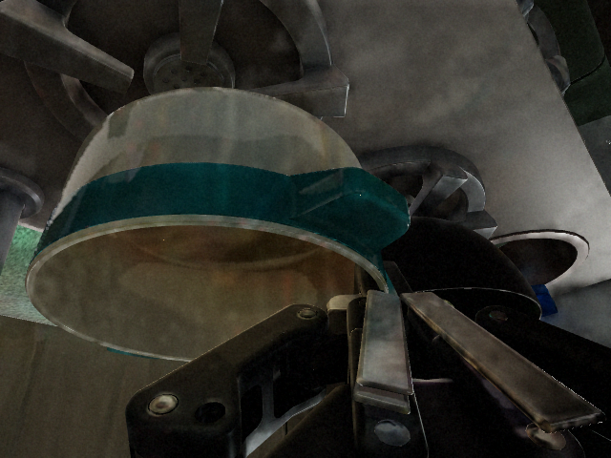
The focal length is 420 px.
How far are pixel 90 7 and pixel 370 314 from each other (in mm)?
162

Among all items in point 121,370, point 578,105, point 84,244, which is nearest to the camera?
point 84,244

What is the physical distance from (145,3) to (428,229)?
172mm

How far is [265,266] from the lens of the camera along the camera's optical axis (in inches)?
9.02

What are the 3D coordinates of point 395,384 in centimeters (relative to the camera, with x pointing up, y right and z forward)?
(-2.6, 1.5, 7.1)

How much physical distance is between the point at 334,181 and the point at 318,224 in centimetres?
1.3

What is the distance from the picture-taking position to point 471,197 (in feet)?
0.930

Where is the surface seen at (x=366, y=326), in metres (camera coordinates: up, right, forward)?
(-0.022, 0.014, 0.097)

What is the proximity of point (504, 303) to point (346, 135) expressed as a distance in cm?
16.7

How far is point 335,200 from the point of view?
105mm

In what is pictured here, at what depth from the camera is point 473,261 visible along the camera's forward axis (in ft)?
0.713

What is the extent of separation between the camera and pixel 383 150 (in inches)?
9.97

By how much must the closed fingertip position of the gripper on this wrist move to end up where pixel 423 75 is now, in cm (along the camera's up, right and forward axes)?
(9.9, 3.1, 3.9)

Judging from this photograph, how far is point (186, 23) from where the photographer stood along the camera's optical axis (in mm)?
150

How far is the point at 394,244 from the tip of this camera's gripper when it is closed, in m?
0.057

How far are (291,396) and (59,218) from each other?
8.2cm

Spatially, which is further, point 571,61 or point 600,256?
point 571,61

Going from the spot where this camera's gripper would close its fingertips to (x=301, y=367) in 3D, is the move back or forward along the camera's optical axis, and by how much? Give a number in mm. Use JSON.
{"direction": "back", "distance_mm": 54}

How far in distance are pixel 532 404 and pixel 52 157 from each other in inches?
9.93

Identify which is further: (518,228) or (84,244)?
(518,228)

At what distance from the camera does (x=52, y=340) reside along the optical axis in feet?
2.040

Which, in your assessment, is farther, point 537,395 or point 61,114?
point 61,114

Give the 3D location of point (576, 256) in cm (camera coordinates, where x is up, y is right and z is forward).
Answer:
(-2.6, 25.8, 40.3)

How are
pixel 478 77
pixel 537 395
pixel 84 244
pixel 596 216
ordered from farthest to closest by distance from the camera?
pixel 596 216 → pixel 478 77 → pixel 84 244 → pixel 537 395

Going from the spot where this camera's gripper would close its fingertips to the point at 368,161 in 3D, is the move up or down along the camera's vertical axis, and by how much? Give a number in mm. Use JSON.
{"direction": "up", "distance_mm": 62}

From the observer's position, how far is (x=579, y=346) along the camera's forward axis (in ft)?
0.346

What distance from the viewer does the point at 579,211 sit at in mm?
337
